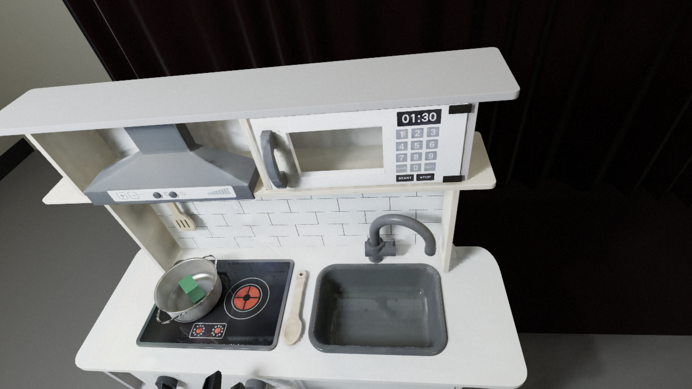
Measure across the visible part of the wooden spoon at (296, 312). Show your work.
Actual span ~ 14.4 cm
Opposite edges: (288, 345), (306, 273)
Span in the image = sqrt((306 - 288)**2 + (345 - 273)**2) = 74 px
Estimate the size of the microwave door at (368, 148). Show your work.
Actual span ~ 25.5 cm
Opposite edges: (262, 156), (463, 142)
Span in the image = sqrt((463 - 262)**2 + (156 - 142)**2) = 201 px
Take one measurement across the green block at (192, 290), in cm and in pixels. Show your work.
Actual span ~ 5.2 cm
Opposite edges: (183, 278), (199, 299)
Span in the image = sqrt((199 - 183)**2 + (299 - 278)**2) = 26 px
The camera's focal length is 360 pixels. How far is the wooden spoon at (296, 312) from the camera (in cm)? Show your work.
Depth = focal length * actual span / span in the image = 360 * 14.4 / 74 = 70.1 cm
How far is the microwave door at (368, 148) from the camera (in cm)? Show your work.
Depth = focal length * actual span / span in the image = 360 * 25.5 / 201 = 45.7 cm
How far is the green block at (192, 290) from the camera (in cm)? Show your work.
Depth = focal length * actual span / span in the image = 360 * 5.2 / 26 = 72.0 cm
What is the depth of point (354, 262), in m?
0.740
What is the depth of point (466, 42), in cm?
115.9
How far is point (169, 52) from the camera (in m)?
1.234
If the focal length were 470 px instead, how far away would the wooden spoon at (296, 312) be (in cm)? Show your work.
Depth = focal length * actual span / span in the image = 470 * 14.4 / 74 = 91.5 cm
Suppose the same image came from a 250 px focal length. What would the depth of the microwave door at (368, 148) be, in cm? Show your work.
Depth = focal length * actual span / span in the image = 250 * 25.5 / 201 = 31.7 cm
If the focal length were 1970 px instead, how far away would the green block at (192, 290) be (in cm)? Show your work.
Depth = focal length * actual span / span in the image = 1970 * 5.2 / 26 = 394.0 cm
